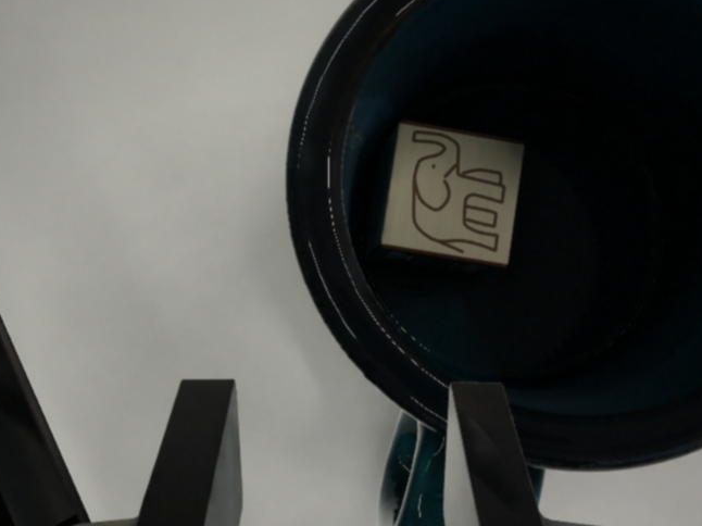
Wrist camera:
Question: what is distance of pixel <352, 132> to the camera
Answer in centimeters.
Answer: Around 19.2 centimeters.

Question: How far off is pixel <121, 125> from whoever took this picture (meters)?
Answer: Pixel <121, 125> sits about 0.269 meters away.

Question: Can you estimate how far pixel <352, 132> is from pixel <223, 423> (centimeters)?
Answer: Around 8.7 centimeters, point to point.

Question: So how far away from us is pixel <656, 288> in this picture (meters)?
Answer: Depth: 0.250 meters.

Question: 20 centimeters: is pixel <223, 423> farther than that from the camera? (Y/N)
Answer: N

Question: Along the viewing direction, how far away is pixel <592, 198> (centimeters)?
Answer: 25.4 centimeters from the camera.

